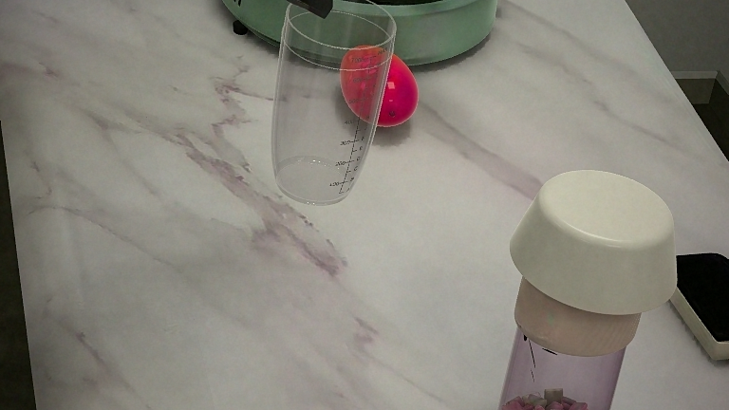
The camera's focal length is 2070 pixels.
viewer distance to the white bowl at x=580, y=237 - 1.37 meters.
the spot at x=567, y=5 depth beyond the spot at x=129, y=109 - 0.29 meters.
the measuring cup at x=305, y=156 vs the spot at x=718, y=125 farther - The spot at x=718, y=125.
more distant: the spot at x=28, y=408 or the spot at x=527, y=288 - The spot at x=28, y=408.
